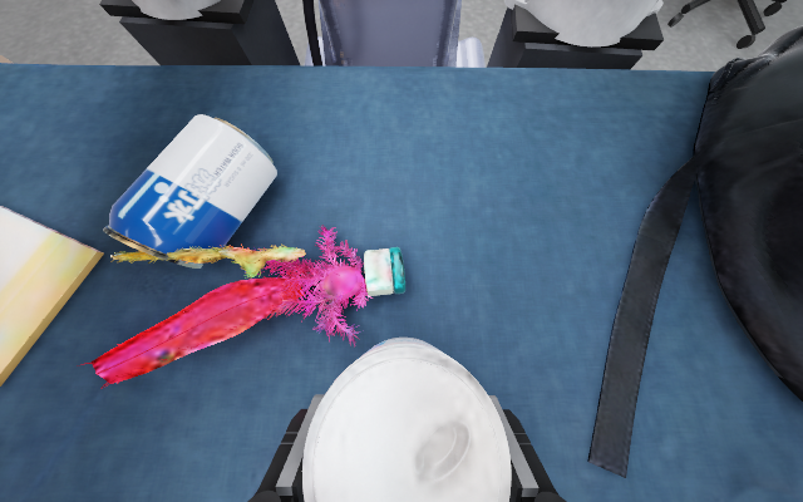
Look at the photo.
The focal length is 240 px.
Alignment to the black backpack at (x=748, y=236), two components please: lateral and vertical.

28.1 cm to the right, 6.5 cm up

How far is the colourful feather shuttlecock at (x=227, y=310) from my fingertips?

13.5 cm

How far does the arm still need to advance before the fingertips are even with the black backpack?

9.8 cm

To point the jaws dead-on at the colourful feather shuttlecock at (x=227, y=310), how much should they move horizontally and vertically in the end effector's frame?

12.1 cm to the left, 2.2 cm up

